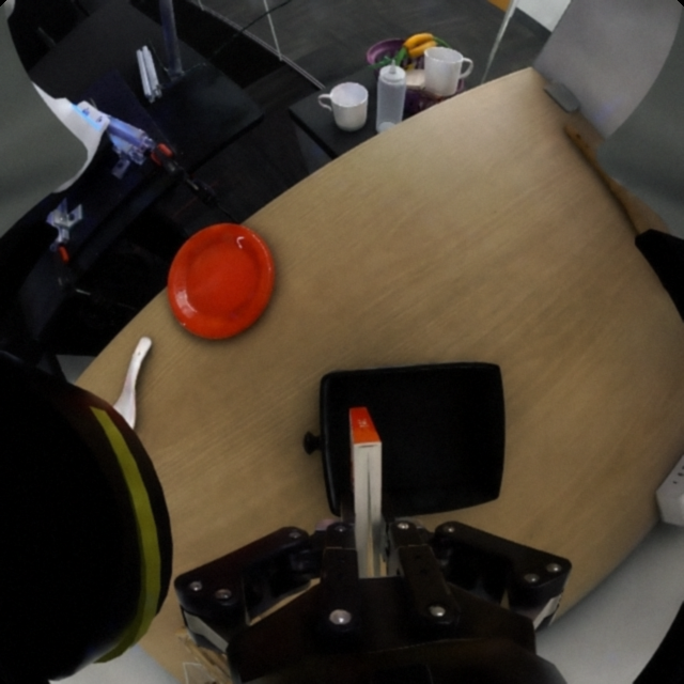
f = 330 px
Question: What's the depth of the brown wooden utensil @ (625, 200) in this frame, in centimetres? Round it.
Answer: 33

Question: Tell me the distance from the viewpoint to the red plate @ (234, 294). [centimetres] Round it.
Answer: 35

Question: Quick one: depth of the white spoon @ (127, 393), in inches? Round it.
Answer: 14

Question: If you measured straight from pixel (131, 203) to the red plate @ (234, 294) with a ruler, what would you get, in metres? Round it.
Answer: 0.30

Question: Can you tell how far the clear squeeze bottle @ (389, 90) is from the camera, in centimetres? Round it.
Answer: 45

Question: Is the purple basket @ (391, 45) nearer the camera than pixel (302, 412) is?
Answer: No.

